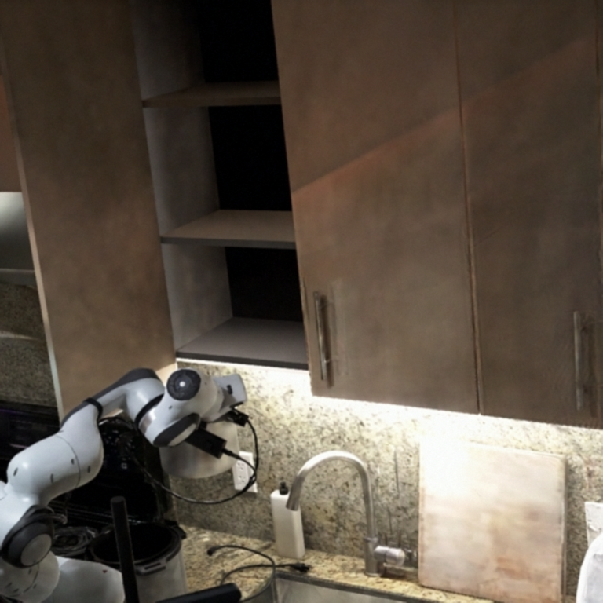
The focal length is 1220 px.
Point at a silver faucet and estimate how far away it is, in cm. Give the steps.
Location: (376, 566)
Opposite edges: (375, 535), (379, 576)
Apparent size = √((379 − 375)² + (576 − 535)²) = 41 px
Physical size ≈ 10.8 cm
Depth = focal length × physical size / apparent size = 1220 × 10.8 / 41 = 321.4 cm
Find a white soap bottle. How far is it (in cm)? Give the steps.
Location: (292, 528)
Opposite edges: (273, 526), (301, 523)
Apparent size = √((301 − 273)² + (526 − 523)²) = 28 px
Physical size ≈ 7.7 cm
Depth = focal length × physical size / apparent size = 1220 × 7.7 / 28 = 335.5 cm
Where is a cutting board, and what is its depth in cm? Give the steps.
Location: (493, 509)
Opposite edges: (491, 599), (494, 446)
Apparent size = √((494 − 491)² + (599 − 446)²) = 153 px
Physical size ≈ 38.1 cm
Depth = focal length × physical size / apparent size = 1220 × 38.1 / 153 = 303.8 cm
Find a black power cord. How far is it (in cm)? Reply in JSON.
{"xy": [296, 566], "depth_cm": 318.0}
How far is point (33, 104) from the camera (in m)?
2.487
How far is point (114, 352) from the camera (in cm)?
275.6
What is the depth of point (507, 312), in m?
2.468
